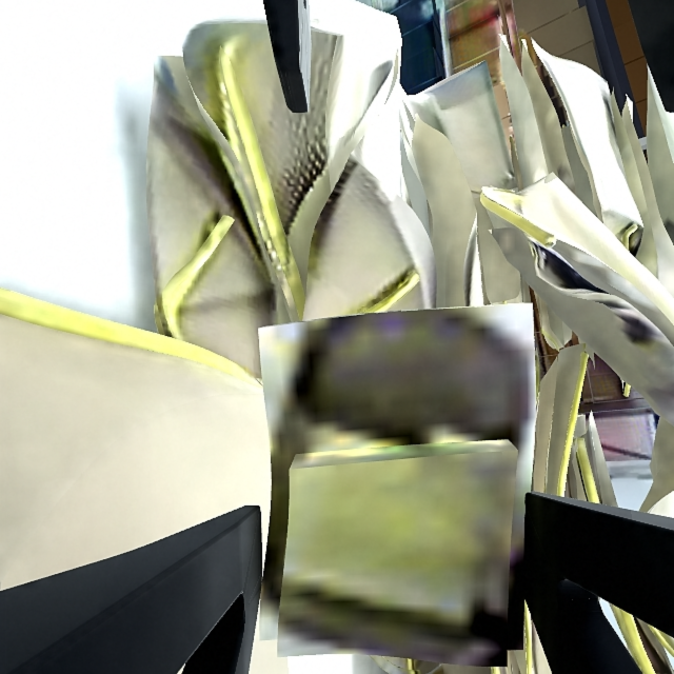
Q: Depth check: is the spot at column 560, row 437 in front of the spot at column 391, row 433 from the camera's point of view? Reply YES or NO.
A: NO.
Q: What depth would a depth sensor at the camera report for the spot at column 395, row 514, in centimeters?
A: 6.6 centimeters.
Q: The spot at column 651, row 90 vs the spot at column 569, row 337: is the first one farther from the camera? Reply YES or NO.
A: NO.
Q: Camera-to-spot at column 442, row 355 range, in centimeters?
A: 6.9 centimeters.
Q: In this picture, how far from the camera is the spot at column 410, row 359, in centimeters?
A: 6.9 centimeters.
